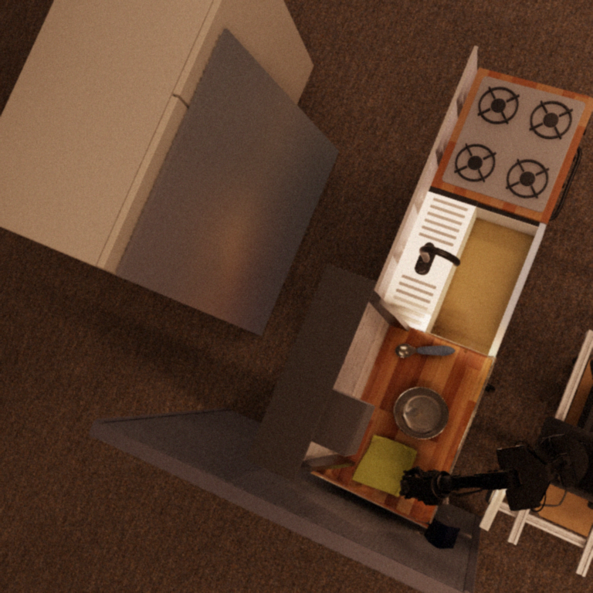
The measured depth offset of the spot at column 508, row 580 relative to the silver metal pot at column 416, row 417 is thirty-eight centimetres.
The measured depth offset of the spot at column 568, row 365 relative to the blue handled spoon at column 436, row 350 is forty-four centimetres.
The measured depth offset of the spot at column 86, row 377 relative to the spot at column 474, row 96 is seventy-one centimetres.
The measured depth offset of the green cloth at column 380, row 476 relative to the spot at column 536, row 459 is forty-three centimetres.
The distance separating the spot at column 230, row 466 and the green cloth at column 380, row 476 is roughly thirty-four centimetres.
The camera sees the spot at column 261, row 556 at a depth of two hundred fifteen centimetres.
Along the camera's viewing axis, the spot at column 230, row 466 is one hundred fifty-five centimetres out.
